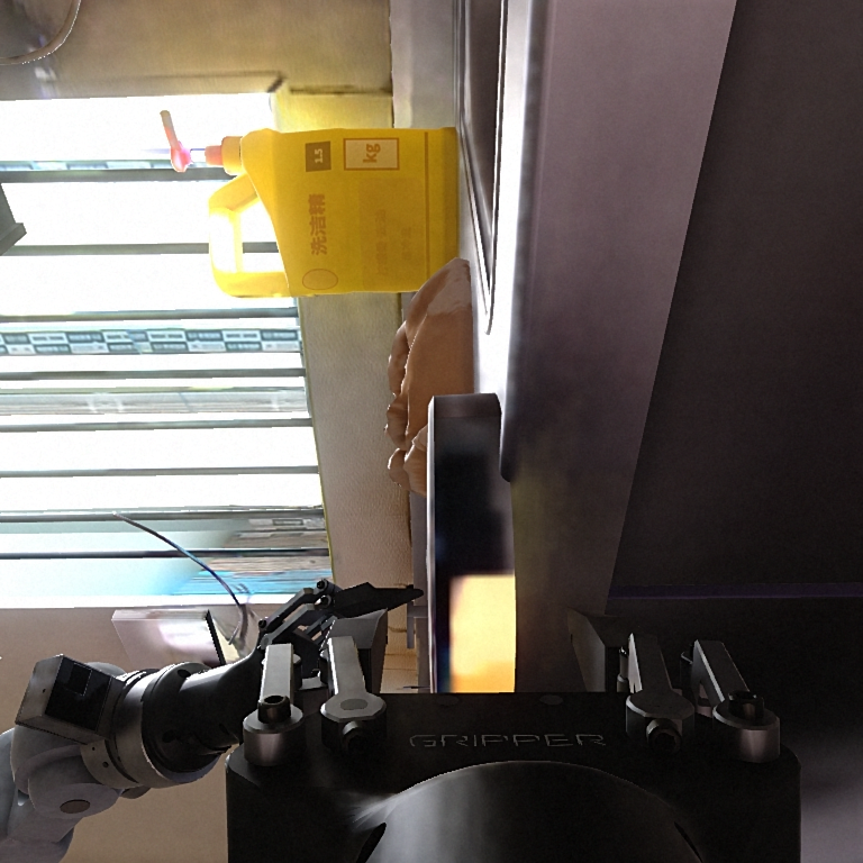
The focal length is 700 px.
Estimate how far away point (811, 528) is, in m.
0.286
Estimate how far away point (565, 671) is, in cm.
31.0
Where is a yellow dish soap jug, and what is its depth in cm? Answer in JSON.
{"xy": [327, 234], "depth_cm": 61.8}
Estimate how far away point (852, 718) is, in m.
0.373
